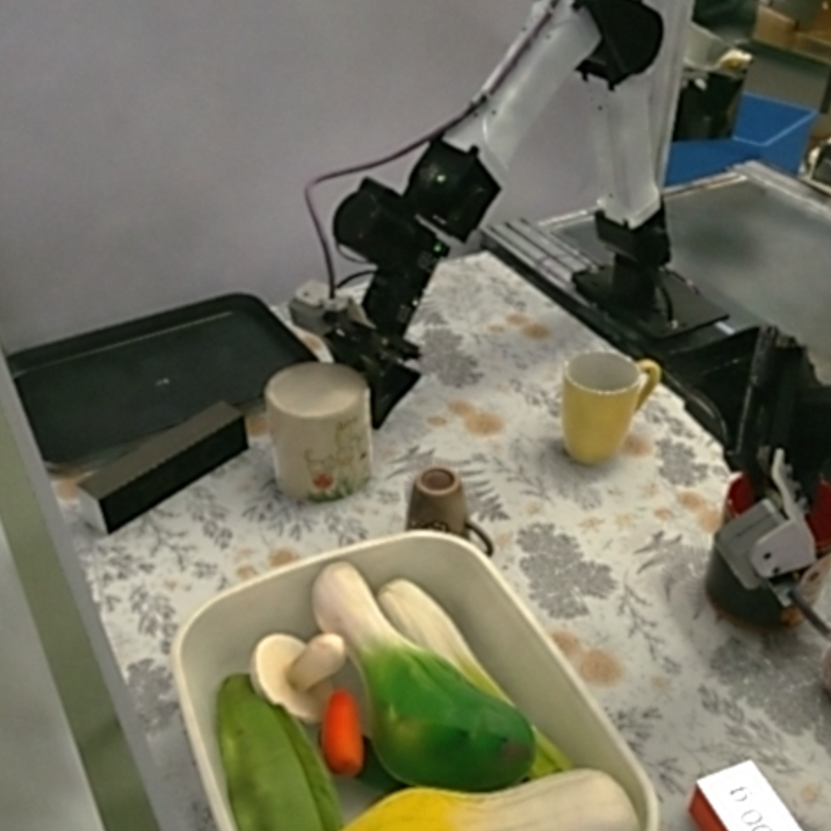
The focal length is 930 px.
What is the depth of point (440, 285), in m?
1.325
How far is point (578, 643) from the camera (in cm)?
83.3
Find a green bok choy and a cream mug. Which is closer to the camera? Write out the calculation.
Green bok choy: pixel (457, 742), depth ≈ 64.2 cm
Cream mug: pixel (303, 410), depth ≈ 91.0 cm
Comparison: 64.2 < 91.0
Answer: green bok choy
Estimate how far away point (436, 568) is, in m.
0.832
